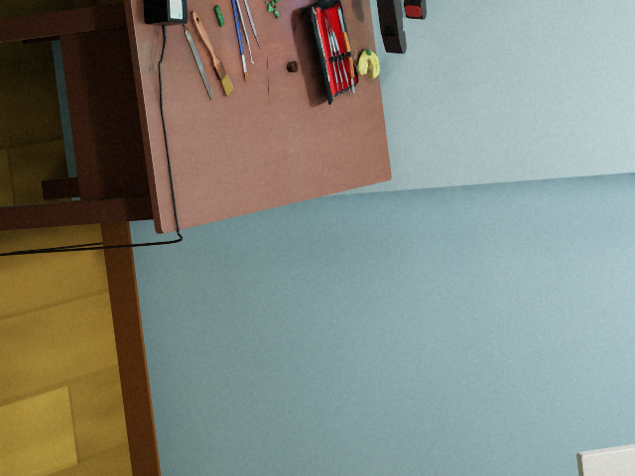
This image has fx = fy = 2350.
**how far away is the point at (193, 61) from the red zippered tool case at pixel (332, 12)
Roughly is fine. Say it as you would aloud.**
Two feet

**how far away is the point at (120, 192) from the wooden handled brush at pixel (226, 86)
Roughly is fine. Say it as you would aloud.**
One foot

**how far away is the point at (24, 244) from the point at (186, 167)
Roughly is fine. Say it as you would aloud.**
Four feet

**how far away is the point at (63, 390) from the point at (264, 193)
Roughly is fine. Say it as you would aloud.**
Four feet

